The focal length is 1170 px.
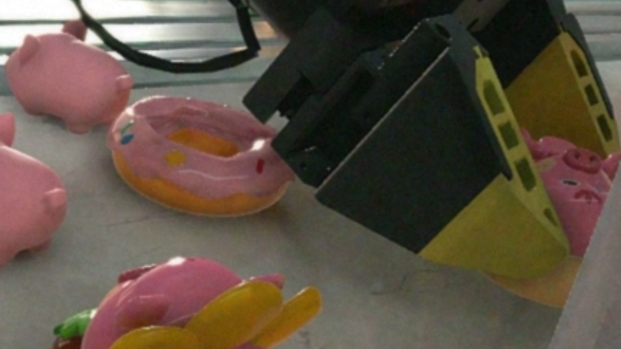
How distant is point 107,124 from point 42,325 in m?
0.134

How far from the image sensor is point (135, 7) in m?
0.554

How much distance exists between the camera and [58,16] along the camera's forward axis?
51.9 cm

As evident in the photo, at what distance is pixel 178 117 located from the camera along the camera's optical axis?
15.86 inches

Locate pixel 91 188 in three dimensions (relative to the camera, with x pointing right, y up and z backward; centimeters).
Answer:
(-6.9, -0.5, -37.6)

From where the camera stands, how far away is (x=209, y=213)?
0.371 metres

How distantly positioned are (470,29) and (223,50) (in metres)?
0.169

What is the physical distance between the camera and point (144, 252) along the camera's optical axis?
346 mm

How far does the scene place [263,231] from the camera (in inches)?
14.76

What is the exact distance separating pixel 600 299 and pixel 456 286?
176mm

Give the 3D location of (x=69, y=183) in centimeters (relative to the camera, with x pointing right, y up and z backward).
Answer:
(-7.6, -0.3, -37.6)

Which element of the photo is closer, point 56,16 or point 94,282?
point 94,282

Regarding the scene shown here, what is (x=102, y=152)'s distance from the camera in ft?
1.317

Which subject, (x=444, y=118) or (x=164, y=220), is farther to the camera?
(x=164, y=220)

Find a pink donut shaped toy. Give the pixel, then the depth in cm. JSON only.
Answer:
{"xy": [178, 174], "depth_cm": 36.3}

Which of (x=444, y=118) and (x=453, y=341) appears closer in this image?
(x=444, y=118)

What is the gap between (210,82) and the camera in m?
0.534

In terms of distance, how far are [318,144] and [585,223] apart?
81 millimetres

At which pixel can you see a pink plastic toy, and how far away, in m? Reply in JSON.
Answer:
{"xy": [15, 191], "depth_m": 0.312}
